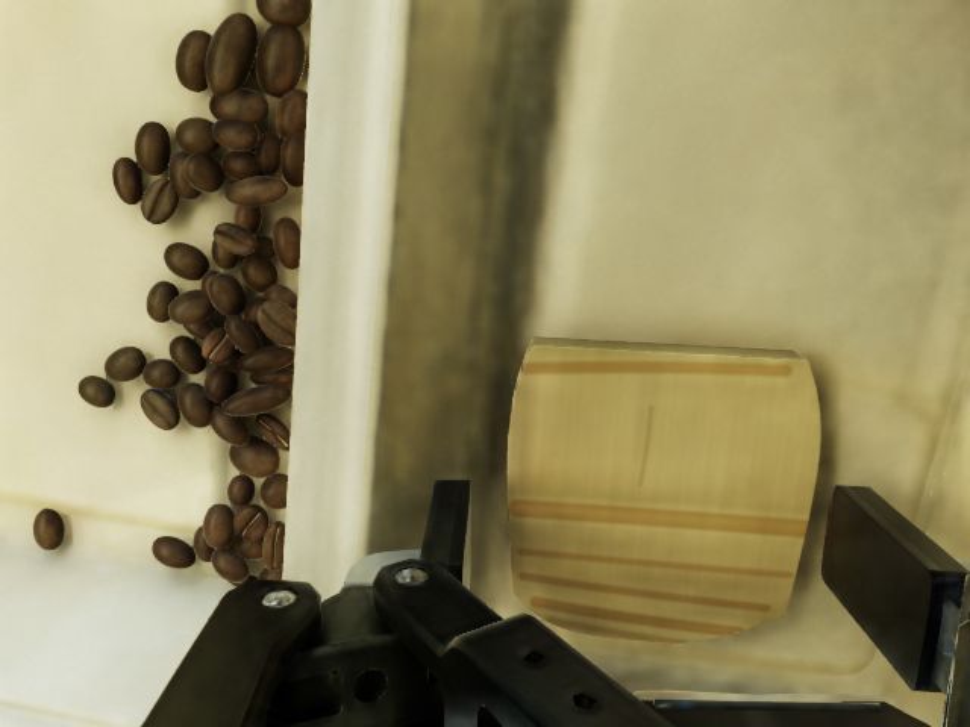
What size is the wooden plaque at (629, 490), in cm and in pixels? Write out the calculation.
Actual size ≈ 6.3 cm
Endpoints: (508, 484), (812, 501)
Size in the image = sqrt((812 - 508)^2 + (501 - 484)^2) = 304 px
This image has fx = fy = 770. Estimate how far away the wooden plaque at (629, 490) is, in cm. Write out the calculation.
Distance from the camera = focal length * actual size / size in the image = 770 * 6.3 / 304 = 16.0 cm
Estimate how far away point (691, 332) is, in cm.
16.2
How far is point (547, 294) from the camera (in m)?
0.163
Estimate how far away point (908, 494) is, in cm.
16.8
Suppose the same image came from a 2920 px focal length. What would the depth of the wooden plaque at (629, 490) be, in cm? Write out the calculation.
Distance from the camera = focal length * actual size / size in the image = 2920 * 6.3 / 304 = 60.5 cm
